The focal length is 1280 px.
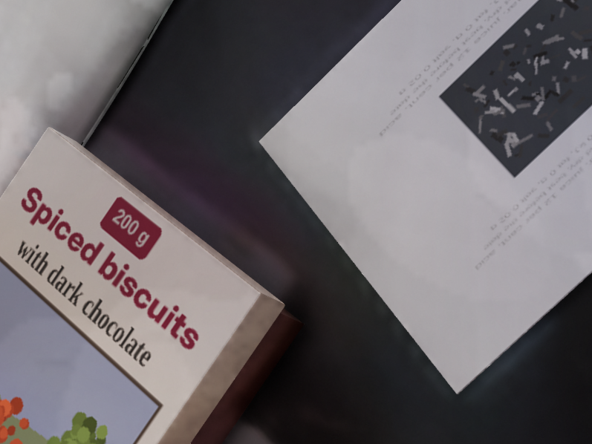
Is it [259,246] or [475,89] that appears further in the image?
[259,246]

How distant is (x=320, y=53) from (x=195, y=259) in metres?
0.10

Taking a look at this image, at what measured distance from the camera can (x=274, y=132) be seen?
0.49m

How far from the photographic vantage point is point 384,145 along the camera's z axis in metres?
0.46

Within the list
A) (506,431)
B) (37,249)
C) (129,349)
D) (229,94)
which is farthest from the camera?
(229,94)

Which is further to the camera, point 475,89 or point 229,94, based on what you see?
point 229,94

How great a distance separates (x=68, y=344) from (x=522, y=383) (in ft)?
0.52

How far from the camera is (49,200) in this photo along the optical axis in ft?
1.56

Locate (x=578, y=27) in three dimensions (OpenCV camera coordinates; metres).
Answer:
(0.096, -0.067, 0.436)

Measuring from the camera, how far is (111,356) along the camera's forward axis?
0.44 metres

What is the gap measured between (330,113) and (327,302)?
2.85 inches

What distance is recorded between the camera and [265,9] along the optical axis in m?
0.51

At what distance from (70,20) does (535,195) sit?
199 mm

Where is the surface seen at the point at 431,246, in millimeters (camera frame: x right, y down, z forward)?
(46, 8, 439)

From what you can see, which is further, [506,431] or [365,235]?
[365,235]

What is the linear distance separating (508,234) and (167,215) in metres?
0.12

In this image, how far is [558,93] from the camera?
43.2cm

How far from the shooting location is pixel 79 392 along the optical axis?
0.45 metres

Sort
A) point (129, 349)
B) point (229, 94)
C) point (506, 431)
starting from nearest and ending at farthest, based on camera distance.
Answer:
point (506, 431) < point (129, 349) < point (229, 94)

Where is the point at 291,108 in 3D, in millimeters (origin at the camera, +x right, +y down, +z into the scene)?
(-2, -43, 489)

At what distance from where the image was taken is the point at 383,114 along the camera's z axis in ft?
1.52

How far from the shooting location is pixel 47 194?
1.569 feet

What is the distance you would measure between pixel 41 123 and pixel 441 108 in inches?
6.58
